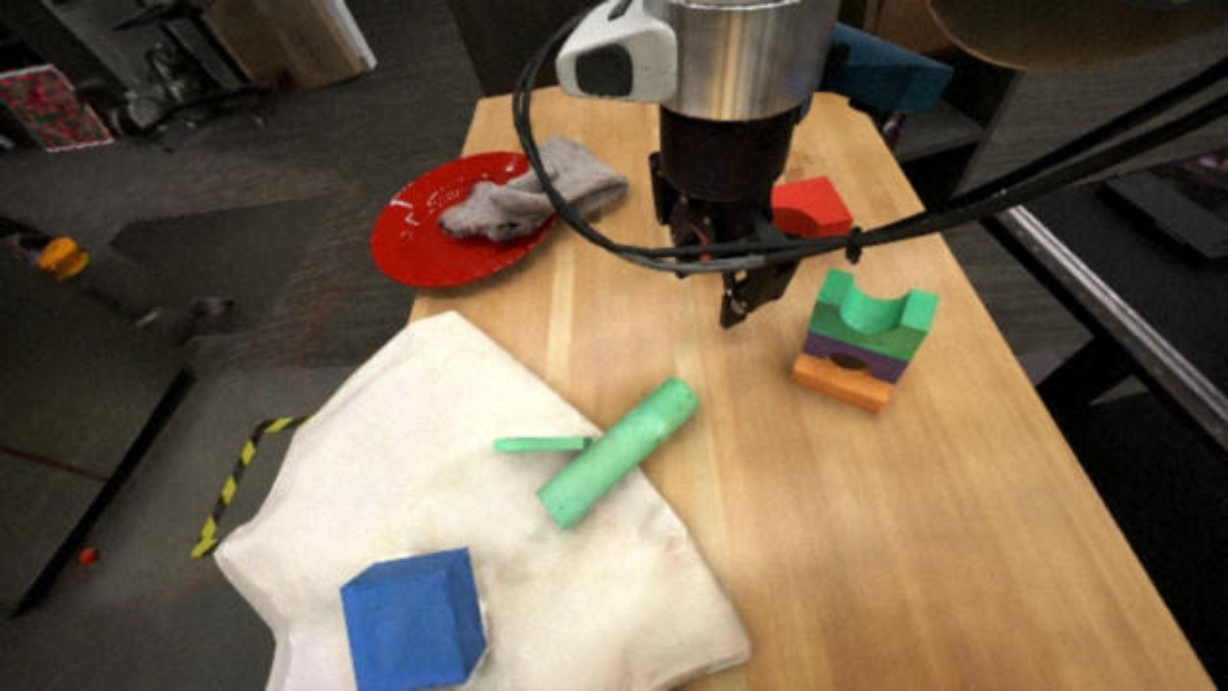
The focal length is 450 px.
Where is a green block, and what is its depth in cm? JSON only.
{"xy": [586, 484], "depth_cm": 34.4}
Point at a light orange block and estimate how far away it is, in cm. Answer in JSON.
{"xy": [837, 377], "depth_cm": 37.9}
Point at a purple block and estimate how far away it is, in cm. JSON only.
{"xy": [885, 365], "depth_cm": 35.3}
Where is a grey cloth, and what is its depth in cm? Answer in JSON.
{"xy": [517, 198], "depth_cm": 51.1}
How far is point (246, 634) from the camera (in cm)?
132.3
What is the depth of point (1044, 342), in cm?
142.3
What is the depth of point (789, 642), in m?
0.302
